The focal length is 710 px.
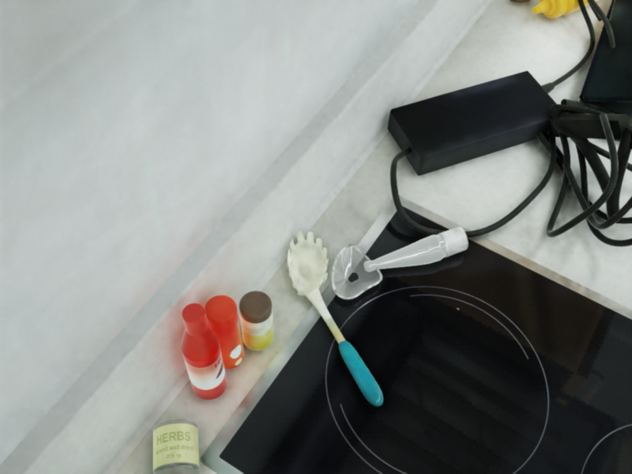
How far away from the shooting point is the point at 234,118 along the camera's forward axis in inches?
18.66

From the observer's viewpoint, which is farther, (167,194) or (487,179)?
(487,179)

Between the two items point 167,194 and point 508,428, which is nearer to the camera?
point 167,194

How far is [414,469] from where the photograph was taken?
52.1cm

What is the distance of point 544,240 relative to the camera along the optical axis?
653 millimetres

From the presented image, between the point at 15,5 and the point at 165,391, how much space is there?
1.114 feet

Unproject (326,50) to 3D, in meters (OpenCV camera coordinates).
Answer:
(0.008, -0.145, 0.555)

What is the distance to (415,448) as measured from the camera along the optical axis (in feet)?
1.74

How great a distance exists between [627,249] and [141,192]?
0.45m

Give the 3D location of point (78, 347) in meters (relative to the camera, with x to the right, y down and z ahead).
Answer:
(-0.144, 0.067, 0.434)

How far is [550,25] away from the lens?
83.8 cm

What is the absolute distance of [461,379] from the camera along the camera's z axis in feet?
1.85

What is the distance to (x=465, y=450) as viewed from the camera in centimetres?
53.0

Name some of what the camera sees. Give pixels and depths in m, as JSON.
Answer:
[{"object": "kitchen utensil", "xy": [305, 258], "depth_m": 0.629}, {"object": "small spice jar", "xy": [253, 301], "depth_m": 0.543}, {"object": "translucent utensil", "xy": [352, 256], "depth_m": 0.625}, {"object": "red sauce bottle", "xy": [198, 335], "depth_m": 0.482}, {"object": "power adapter", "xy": [454, 115], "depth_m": 0.705}]

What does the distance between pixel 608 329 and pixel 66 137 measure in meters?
0.46

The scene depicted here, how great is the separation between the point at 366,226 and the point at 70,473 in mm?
325

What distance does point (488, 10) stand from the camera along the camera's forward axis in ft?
2.79

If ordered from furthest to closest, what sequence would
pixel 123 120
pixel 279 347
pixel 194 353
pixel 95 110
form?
pixel 279 347 > pixel 194 353 > pixel 123 120 > pixel 95 110
